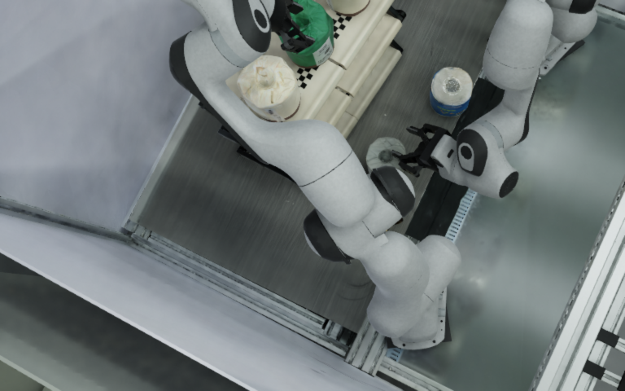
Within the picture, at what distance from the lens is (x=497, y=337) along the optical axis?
1.79 metres

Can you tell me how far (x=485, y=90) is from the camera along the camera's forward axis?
1.90 m

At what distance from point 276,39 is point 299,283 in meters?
0.69

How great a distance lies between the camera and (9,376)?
68.99 inches

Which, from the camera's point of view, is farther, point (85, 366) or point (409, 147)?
point (409, 147)

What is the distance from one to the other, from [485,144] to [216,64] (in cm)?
66.8

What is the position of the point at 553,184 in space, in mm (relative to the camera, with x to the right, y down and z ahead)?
(657, -30, 1838)

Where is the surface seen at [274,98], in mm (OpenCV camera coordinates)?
(-78, -201, 1395)

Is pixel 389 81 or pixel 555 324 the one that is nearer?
pixel 555 324

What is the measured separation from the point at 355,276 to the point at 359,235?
0.67m

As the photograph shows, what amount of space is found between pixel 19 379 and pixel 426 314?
3.593 ft

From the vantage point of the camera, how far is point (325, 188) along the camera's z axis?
1.10 meters

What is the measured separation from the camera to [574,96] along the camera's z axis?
1872 millimetres

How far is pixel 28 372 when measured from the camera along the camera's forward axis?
3.207 ft

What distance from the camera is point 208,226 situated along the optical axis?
193.5 cm

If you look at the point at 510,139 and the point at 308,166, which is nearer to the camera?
the point at 308,166

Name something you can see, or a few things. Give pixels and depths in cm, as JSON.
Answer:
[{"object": "cream paper roll", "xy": [270, 86], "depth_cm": 140.8}]

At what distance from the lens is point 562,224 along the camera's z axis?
1.82 meters
